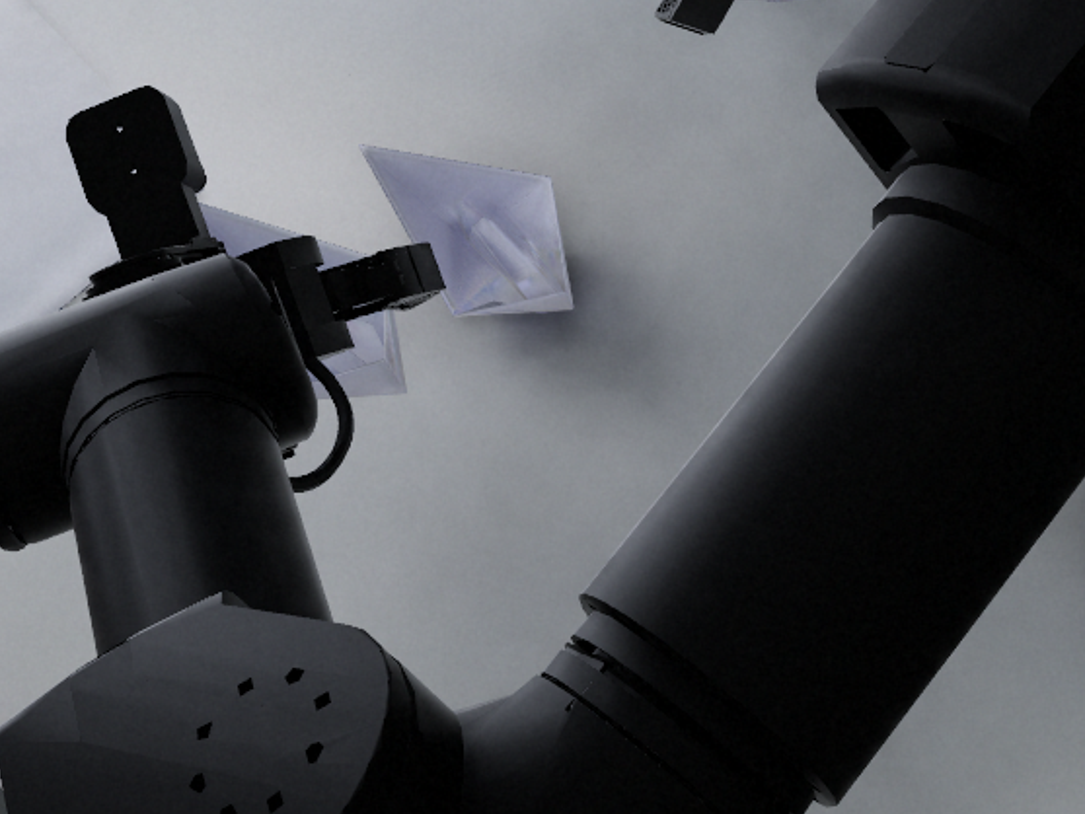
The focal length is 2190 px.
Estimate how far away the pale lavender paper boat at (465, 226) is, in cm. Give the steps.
Real size ≈ 8.5 cm
Opposite edges: (463, 162), (470, 315)
Size in pixels = √((470 − 463)² + (315 − 162)²) = 153 px
Distance = focal length × real size / size in pixels = 2190 × 8.5 / 153 = 121.7 cm
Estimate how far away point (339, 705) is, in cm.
54.4
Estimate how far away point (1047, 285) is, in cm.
56.6
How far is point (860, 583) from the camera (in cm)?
54.6
